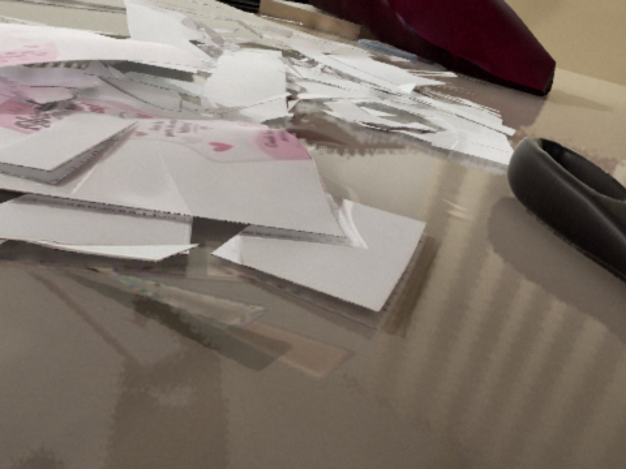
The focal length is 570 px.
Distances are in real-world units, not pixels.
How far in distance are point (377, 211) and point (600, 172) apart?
0.264 ft

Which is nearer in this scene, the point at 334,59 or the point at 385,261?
the point at 385,261

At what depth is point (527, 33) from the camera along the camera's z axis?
1.684 ft

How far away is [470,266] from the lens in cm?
13.2

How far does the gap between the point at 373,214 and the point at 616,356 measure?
0.06 m

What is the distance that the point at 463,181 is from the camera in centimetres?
19.7

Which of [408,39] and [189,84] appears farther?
[408,39]

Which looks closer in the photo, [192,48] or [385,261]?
[385,261]

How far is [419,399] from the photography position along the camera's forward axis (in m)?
0.08

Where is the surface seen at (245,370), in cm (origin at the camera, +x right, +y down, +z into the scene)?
(-1.0, 1.9, 8.2)

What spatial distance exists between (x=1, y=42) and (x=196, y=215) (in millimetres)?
109

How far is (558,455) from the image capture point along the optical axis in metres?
0.08

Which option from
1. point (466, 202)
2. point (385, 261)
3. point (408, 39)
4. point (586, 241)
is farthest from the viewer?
point (408, 39)

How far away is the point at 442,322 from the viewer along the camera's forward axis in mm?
106

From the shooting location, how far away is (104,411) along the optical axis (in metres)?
0.07

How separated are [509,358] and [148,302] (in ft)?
0.20

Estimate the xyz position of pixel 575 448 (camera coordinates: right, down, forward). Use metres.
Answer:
(0.038, 0.031, 0.081)

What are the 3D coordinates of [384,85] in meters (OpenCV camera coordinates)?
(0.042, -0.089, 0.340)

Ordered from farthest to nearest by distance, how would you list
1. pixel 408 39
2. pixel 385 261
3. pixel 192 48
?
pixel 408 39 → pixel 192 48 → pixel 385 261

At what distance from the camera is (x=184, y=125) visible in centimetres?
16.7

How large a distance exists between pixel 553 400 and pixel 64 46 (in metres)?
0.17

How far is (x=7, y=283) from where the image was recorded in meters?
0.09
